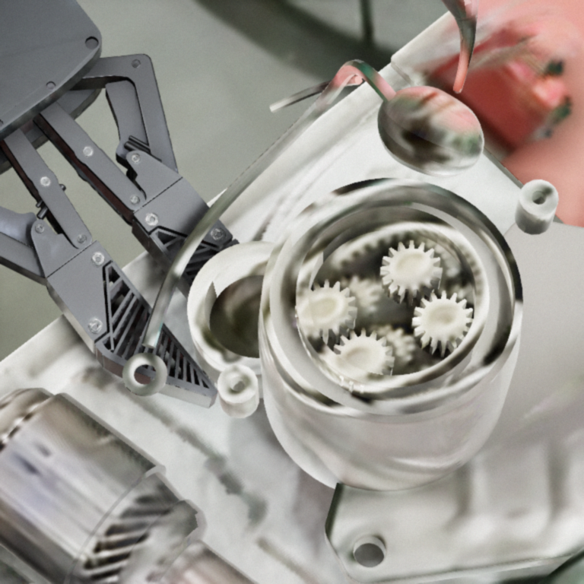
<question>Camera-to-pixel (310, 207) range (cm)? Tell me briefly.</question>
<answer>I'd say 65.8 centimeters.</answer>
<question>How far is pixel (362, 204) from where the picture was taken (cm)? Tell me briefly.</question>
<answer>67.2 centimeters.</answer>
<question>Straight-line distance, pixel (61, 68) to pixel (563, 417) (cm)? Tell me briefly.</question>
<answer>Best guess: 22.4 centimeters.</answer>
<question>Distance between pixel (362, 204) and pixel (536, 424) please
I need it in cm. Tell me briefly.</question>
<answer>Looks like 10.8 centimeters.</answer>
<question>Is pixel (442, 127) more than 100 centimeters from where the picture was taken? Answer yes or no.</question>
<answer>no</answer>
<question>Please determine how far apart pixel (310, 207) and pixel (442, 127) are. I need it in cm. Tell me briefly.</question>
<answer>Approximately 5.1 centimeters.</answer>
